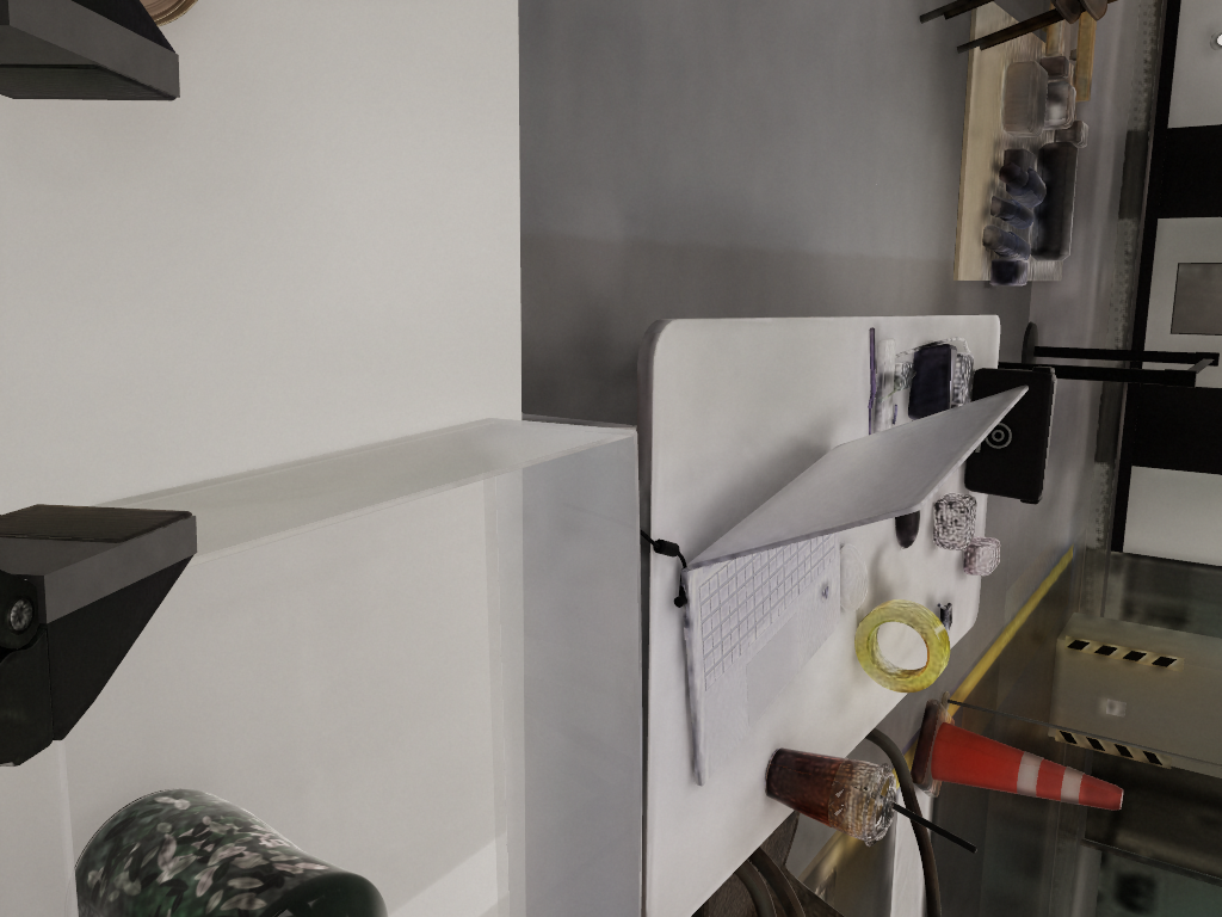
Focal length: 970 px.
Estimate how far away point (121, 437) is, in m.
0.328
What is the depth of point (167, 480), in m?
0.344
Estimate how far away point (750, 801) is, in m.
1.076
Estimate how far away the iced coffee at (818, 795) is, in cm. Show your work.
Actual size ≈ 13.9 cm
Edge pixels: (765, 787), (892, 807)
Apparent size = √((892 − 765)² + (807 − 787)²) = 129 px
Distance from the camera = focal length × actual size ÷ apparent size = 970 × 13.9 ÷ 129 = 104.5 cm
